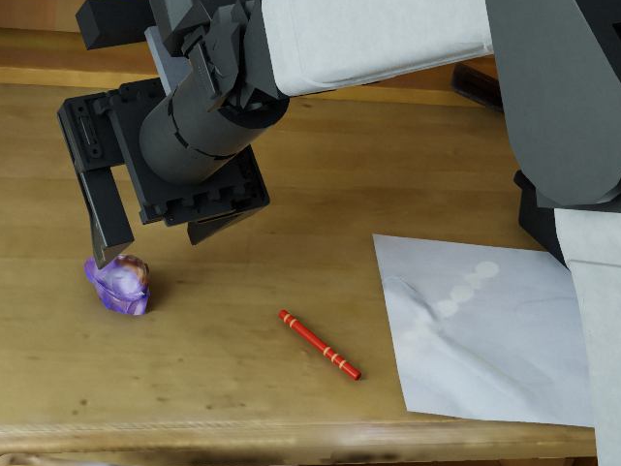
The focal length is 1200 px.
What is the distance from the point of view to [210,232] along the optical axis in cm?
86.0

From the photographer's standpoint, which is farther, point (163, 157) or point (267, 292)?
point (267, 292)

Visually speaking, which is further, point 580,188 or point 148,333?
point 148,333

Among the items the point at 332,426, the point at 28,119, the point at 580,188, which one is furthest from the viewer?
the point at 28,119

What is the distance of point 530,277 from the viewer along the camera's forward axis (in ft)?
3.34

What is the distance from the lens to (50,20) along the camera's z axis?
3.894ft

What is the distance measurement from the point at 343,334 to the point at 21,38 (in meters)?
0.48

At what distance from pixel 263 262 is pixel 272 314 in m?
0.07

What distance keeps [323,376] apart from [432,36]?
40.6 cm

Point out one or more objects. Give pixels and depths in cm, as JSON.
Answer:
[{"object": "red stick", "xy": [320, 343], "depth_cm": 89.2}]

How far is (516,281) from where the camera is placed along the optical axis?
1.01 m

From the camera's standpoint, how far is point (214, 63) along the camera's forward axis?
0.65m

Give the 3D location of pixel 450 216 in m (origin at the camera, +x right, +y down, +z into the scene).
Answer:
(0.125, -0.015, 1.076)

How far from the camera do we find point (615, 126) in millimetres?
415

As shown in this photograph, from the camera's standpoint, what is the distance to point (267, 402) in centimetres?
84.2

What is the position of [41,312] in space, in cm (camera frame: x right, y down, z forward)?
(-19.8, 5.9, 87.6)

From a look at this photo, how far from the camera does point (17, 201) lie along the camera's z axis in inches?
38.60

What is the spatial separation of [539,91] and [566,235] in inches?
2.32
